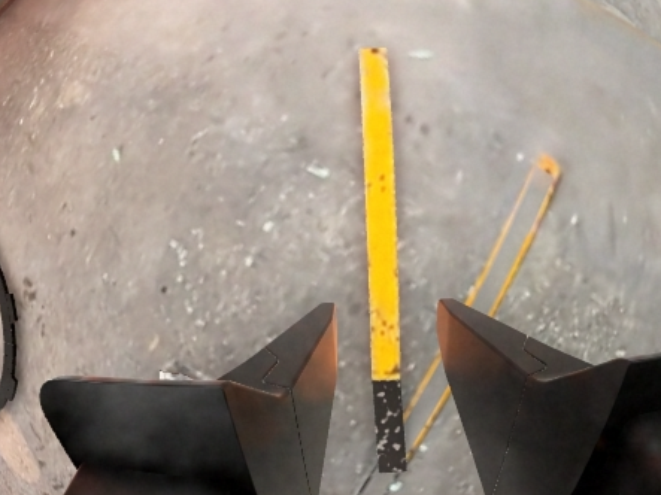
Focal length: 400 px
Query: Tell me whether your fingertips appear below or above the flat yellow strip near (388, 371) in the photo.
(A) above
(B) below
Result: (A)
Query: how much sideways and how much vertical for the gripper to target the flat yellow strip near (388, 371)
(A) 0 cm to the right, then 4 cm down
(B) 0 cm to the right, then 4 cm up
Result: (A)
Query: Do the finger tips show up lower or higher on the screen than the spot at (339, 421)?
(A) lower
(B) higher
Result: (B)
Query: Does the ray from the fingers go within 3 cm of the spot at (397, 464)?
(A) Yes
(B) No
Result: (B)
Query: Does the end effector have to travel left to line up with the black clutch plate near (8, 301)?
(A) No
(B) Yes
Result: (B)
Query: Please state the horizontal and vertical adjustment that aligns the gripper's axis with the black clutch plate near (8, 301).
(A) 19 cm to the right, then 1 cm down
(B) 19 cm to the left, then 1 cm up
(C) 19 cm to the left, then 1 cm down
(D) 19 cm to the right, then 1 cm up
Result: (C)
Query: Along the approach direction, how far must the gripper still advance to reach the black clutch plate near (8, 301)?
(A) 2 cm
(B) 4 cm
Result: (B)
